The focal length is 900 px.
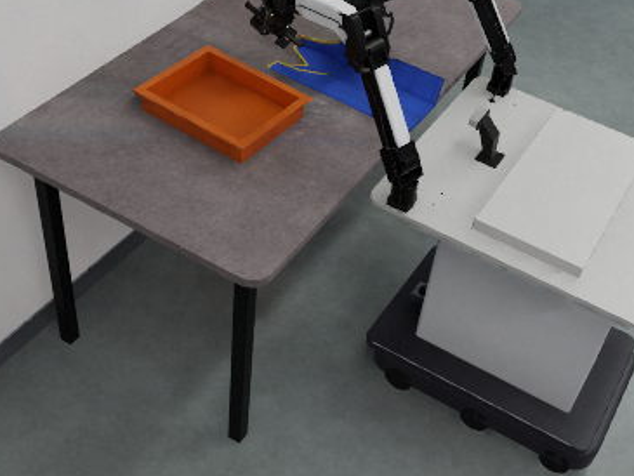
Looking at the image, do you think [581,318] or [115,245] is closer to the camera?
[581,318]

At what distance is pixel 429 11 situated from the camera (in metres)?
2.809

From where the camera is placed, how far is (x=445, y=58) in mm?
2625

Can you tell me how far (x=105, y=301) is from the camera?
9.297 ft

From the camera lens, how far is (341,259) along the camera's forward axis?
3.053 meters

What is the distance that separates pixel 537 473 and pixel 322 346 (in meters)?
0.737

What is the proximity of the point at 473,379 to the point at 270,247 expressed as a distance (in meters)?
0.859

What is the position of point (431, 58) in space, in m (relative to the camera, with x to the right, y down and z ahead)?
(0.334, -0.524, 2.618)

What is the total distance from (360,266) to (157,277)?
2.186 feet

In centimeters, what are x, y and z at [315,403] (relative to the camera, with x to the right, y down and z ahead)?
(-0.4, 48.1, 262.6)

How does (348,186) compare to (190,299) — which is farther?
(190,299)

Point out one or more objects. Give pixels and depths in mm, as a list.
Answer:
- orange container [226,106]: 2350 mm

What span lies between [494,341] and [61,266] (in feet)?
3.919

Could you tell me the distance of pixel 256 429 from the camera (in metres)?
2.547

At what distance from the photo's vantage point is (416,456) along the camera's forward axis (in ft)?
8.293

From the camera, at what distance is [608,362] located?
2.636 meters

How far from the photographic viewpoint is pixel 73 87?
7.725 ft

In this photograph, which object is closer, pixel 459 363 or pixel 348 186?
pixel 348 186
